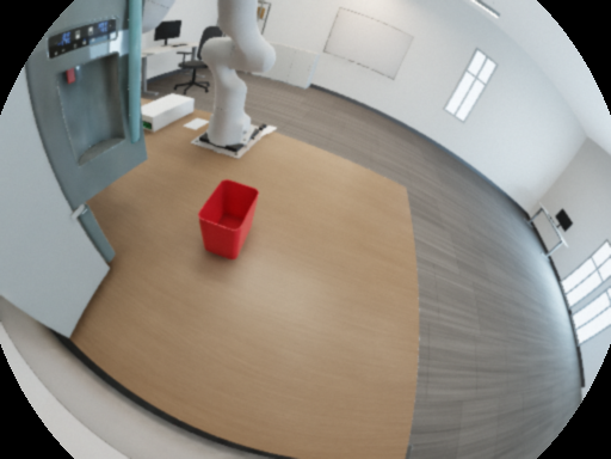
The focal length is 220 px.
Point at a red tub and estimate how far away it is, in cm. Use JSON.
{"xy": [233, 215], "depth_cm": 57.7}
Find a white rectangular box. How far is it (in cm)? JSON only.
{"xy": [159, 114], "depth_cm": 69.7}
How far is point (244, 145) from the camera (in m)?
0.80
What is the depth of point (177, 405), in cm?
26.9
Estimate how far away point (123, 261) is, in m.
0.40
